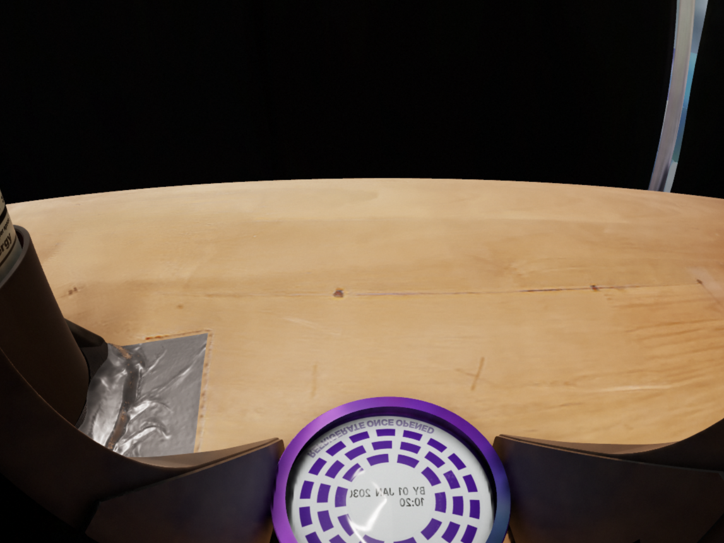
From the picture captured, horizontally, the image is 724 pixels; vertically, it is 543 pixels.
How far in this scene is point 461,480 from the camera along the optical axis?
0.111 metres

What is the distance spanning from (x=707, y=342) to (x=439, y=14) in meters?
0.489

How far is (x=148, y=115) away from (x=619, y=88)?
2.275 feet

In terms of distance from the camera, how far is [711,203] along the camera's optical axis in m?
0.307

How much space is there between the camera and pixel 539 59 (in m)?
0.502

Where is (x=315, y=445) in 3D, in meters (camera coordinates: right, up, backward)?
(-0.015, -0.055, -0.122)

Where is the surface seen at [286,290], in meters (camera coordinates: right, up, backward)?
(-0.036, -0.009, -0.198)

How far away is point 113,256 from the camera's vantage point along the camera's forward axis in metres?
0.227

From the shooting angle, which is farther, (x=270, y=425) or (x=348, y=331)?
(x=348, y=331)

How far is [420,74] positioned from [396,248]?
0.385 metres

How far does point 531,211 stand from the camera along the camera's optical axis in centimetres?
27.3

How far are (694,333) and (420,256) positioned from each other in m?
0.156

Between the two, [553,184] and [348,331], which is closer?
[348,331]

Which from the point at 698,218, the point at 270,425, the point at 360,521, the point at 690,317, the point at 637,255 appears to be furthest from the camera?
the point at 698,218

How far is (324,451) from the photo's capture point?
12.0 centimetres

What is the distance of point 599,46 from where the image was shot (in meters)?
0.464

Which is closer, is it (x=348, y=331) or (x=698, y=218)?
(x=348, y=331)

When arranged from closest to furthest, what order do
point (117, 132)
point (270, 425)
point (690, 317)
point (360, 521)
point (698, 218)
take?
point (360, 521)
point (270, 425)
point (690, 317)
point (698, 218)
point (117, 132)

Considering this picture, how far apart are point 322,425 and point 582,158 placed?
0.615 metres

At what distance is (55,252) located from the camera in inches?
9.13

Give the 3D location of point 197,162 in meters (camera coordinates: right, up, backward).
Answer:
(-0.232, 0.153, -0.538)

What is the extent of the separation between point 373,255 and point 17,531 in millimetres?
214

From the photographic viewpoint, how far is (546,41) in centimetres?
48.7
